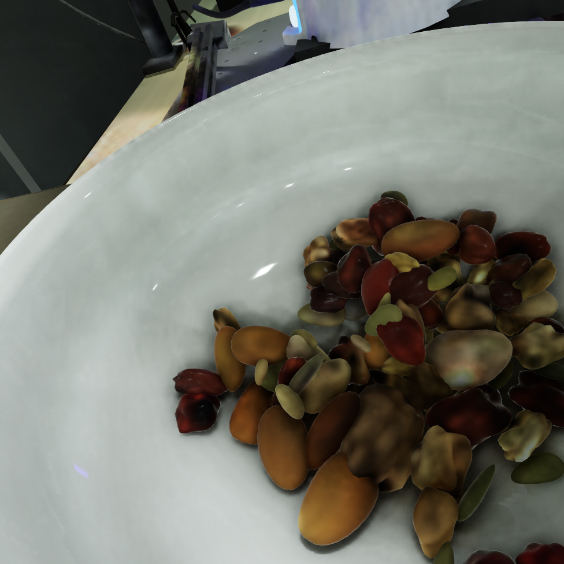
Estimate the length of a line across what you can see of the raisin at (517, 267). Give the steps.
True span: about 2.2 cm
Edge pixels: (490, 298), (546, 236)
Span in the image = sqrt((546 - 490)^2 + (298 - 236)^2) = 84 px
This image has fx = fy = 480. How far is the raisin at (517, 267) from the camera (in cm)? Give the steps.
Depth = focal length * true span / span in the image = 480 * 2.2 / 84 = 12.6 cm
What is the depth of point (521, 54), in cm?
12.4
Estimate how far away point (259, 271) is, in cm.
16.4
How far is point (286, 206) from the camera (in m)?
0.17
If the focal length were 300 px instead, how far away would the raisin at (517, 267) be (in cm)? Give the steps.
Depth = focal length * true span / span in the image = 300 * 2.2 / 84 = 7.9 cm
